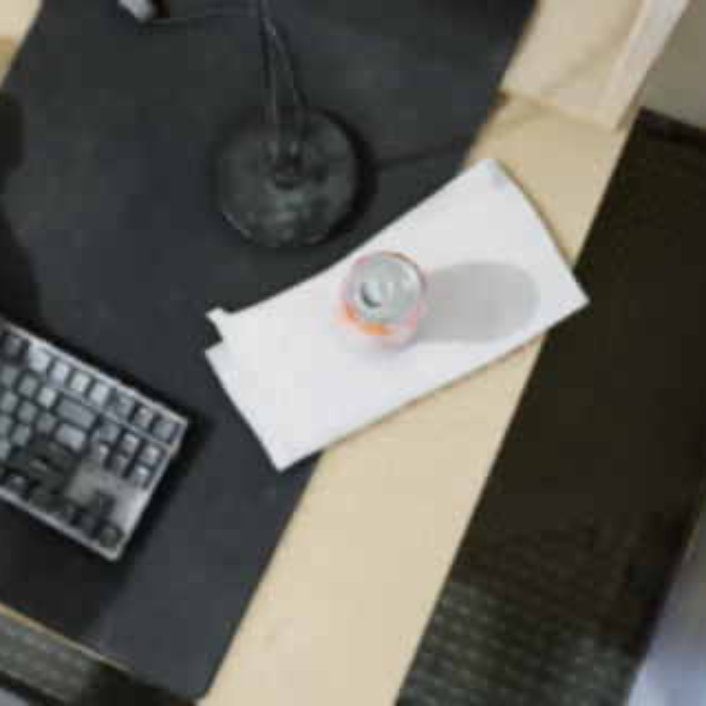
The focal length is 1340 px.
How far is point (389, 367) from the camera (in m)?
1.11
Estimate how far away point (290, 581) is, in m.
1.11
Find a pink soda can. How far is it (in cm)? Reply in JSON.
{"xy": [365, 323], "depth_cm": 101.0}
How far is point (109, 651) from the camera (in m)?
1.11
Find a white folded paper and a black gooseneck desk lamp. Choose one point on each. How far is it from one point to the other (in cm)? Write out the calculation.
White folded paper: pixel (279, 387), depth ≈ 111.9 cm
Black gooseneck desk lamp: pixel (265, 197), depth ≈ 113.2 cm
Gap in the image plane ≈ 16.1 cm
Depth gap = 113.2 - 111.9 = 1.3 cm
Distance = √(gap in the image plane² + depth gap²) = √(16.1² + 1.3²) = 16.2 cm
